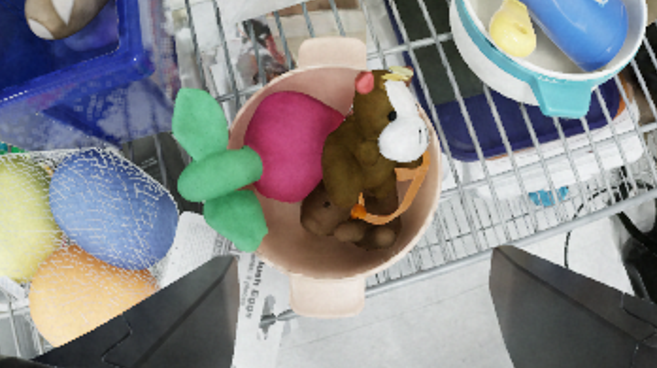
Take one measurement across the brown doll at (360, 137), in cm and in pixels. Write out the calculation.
True size ≈ 5.3 cm
Opposite edges: (323, 146), (424, 122)
Size in the image = √((424 − 323)² + (146 − 122)²) = 104 px
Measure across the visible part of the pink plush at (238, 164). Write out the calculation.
True size ≈ 7.5 cm
Opposite edges: (214, 229), (263, 100)
Size in the image = √((263 − 214)² + (229 − 100)²) = 138 px
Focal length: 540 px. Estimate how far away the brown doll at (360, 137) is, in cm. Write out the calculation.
Distance = focal length × true size ÷ size in the image = 540 × 5.3 ÷ 104 = 27.5 cm
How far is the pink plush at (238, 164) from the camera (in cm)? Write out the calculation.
Distance = focal length × true size ÷ size in the image = 540 × 7.5 ÷ 138 = 29.3 cm
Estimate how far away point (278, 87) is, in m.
0.302
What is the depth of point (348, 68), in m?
0.295
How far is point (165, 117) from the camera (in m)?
0.317
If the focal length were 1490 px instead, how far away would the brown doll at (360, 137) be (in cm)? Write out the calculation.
Distance = focal length × true size ÷ size in the image = 1490 × 5.3 ÷ 104 = 75.9 cm
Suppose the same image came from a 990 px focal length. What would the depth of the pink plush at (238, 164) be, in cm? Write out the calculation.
Distance = focal length × true size ÷ size in the image = 990 × 7.5 ÷ 138 = 53.8 cm
